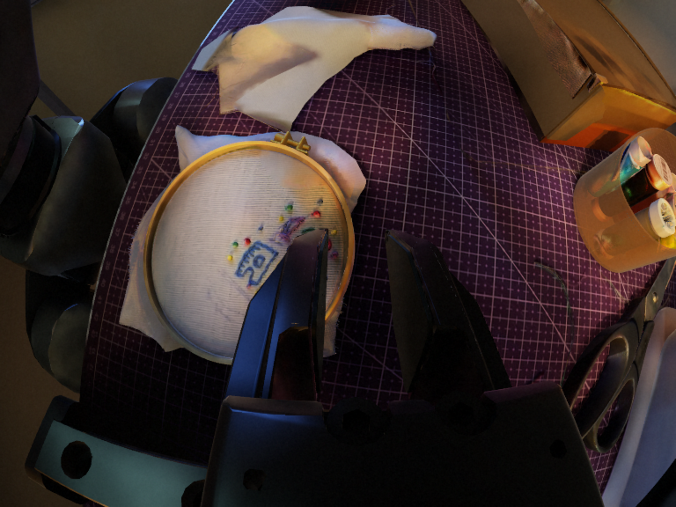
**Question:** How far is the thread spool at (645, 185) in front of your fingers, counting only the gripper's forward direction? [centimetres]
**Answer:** 1.7 centimeters

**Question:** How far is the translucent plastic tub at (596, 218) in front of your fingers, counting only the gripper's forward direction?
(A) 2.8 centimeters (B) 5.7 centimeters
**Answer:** (A)

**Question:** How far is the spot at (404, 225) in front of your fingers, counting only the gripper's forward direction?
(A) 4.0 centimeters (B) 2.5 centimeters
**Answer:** (A)

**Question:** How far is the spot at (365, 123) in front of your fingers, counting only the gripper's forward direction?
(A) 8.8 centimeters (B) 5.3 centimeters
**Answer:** (A)

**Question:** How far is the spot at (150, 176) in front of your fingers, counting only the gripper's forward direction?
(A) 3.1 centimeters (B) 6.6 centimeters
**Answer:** (B)

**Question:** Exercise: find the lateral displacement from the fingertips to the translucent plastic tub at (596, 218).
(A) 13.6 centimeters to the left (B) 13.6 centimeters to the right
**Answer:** (B)

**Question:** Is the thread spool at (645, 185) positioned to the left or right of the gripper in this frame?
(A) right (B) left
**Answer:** (A)

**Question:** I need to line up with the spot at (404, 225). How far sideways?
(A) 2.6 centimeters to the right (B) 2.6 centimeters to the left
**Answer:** (A)

